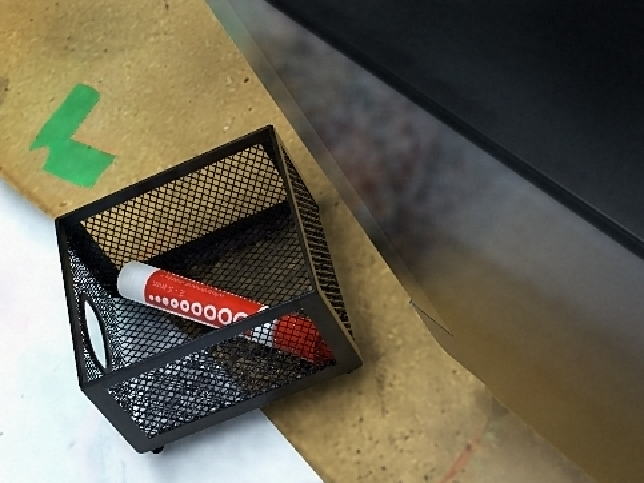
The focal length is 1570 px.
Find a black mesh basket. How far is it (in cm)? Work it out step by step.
Location: (304, 203)
Endpoints: (73, 347), (326, 241)
Span in pixels = √((326 − 73)² + (347 − 241)²) = 274 px
Physical span ≈ 12.2 cm
Depth = focal length × physical span ÷ span in pixels = 1570 × 12.2 ÷ 274 = 69.9 cm
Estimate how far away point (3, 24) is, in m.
0.909
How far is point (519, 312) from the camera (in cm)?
45.2
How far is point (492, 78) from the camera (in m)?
0.351
